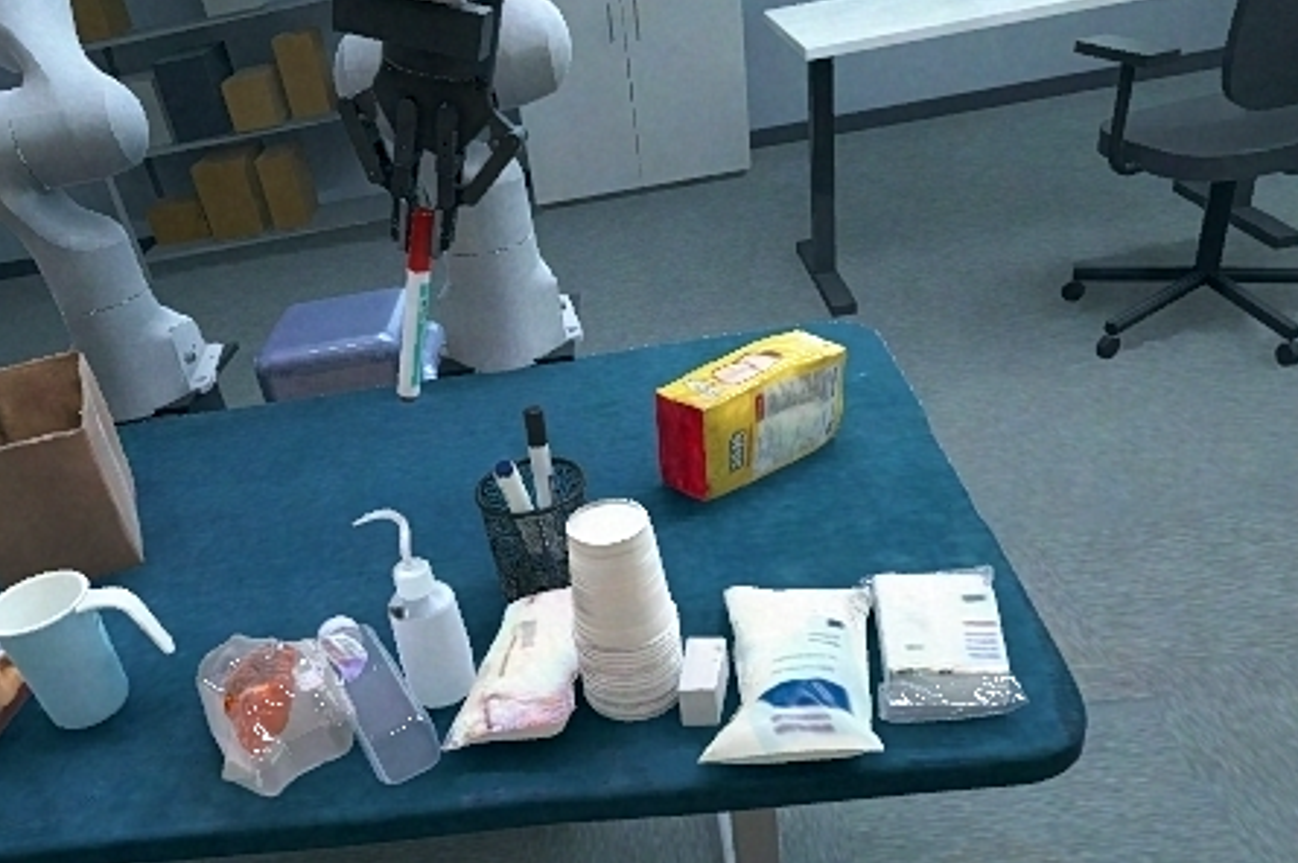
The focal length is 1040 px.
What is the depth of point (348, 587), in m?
0.928
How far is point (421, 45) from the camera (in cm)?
60.5
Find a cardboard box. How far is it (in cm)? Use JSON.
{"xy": [65, 488], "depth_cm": 96.4}
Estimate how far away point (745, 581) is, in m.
0.833
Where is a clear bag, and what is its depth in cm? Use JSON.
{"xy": [298, 698], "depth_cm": 71.3}
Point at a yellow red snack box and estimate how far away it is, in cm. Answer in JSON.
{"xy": [771, 421], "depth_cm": 92.7}
